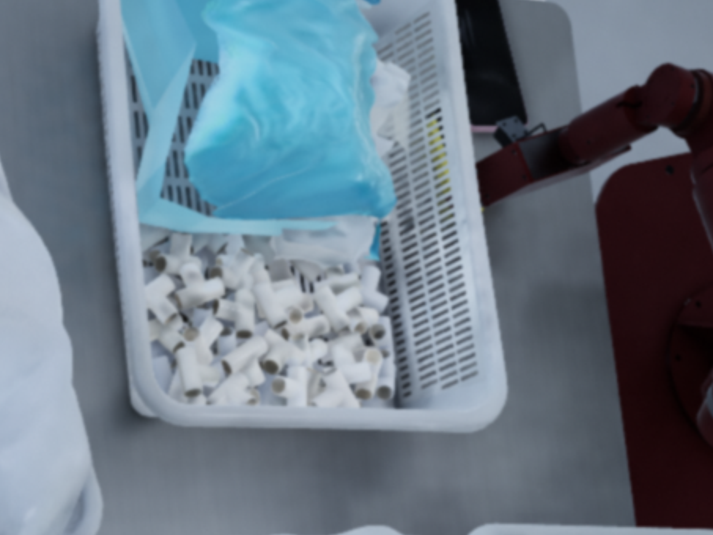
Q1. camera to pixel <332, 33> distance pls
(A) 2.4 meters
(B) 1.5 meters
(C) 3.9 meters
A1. (A) 2.4 meters

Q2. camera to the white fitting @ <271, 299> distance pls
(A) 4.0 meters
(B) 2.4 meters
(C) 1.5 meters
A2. (B) 2.4 meters

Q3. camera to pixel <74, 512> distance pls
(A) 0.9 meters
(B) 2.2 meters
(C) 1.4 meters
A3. (B) 2.2 meters

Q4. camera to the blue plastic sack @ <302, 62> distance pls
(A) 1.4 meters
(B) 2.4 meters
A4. (B) 2.4 meters

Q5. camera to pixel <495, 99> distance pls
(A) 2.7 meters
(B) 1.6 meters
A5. (A) 2.7 meters

